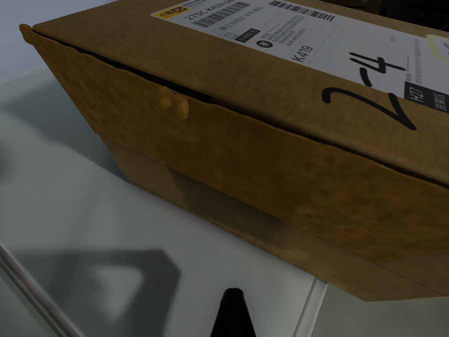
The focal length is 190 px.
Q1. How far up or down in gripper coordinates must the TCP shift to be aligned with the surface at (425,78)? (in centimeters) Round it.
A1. 9 up

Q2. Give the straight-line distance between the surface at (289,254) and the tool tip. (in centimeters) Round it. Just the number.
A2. 5

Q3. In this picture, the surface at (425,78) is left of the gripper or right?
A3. right

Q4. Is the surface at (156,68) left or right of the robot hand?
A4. left

